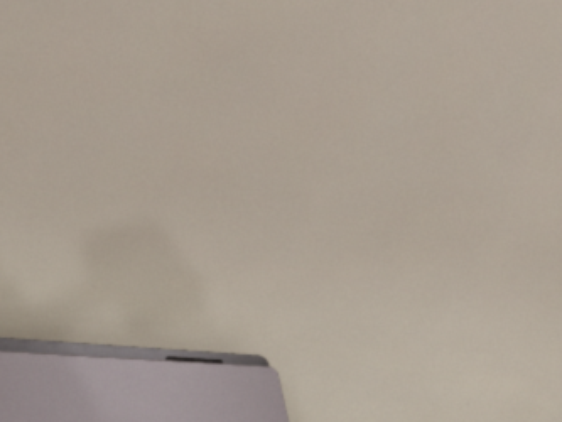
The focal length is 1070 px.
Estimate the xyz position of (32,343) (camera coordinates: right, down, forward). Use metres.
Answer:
(-0.137, 0.073, 0.588)

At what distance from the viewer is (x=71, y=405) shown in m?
0.573

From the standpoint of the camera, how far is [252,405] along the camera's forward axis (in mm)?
641

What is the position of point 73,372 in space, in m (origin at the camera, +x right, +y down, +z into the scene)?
(-0.114, 0.088, 0.585)

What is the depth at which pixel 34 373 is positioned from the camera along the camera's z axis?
1.873ft

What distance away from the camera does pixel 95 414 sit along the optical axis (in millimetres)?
579

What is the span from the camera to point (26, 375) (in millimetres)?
568

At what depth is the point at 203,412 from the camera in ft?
2.031

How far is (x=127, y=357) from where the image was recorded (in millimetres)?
619

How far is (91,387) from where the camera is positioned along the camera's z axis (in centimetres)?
58.6

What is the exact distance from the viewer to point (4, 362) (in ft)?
1.852

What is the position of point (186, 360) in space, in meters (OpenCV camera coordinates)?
(-0.057, 0.089, 0.640)
